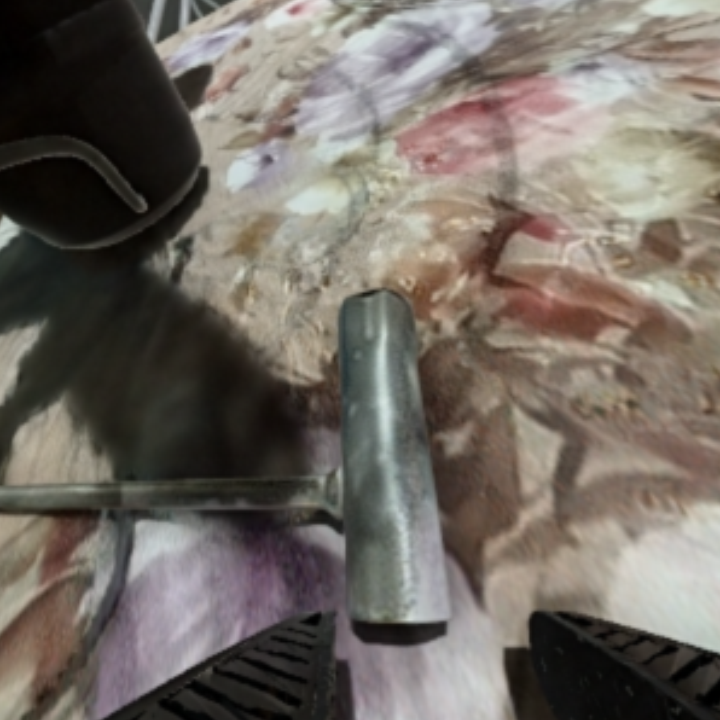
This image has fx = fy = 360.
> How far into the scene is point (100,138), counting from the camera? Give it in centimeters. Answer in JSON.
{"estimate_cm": 14.4}
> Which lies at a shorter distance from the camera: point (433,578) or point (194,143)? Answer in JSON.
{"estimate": "point (433,578)"}
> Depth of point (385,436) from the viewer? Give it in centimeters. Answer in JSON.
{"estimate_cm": 8.8}
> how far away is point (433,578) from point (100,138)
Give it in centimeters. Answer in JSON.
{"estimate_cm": 20.6}
